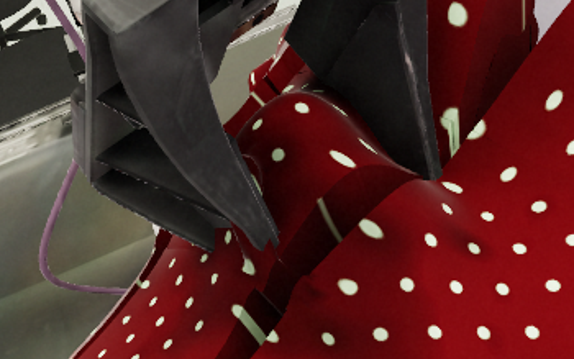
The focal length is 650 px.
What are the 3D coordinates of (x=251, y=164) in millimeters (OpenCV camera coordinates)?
(-11, -4, 194)

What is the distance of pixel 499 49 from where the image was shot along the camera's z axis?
24.2cm

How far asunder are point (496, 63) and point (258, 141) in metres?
0.09

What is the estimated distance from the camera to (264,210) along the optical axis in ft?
0.62

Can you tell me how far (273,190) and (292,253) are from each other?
0.065 ft

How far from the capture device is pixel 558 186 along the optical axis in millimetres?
219

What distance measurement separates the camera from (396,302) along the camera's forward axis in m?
0.19

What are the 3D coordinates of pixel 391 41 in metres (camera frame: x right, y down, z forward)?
(0.031, -0.042, 0.210)

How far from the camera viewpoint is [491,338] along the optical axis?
0.640ft

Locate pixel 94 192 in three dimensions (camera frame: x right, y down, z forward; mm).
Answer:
(-237, 16, 778)

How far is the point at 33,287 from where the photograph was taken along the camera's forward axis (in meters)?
0.67

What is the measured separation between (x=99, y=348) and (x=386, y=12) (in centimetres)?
15.5

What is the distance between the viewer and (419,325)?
189mm

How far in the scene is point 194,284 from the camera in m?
0.22

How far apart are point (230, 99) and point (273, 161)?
2.245 ft

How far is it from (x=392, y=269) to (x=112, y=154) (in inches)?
3.51

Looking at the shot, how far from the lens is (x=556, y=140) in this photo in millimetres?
221
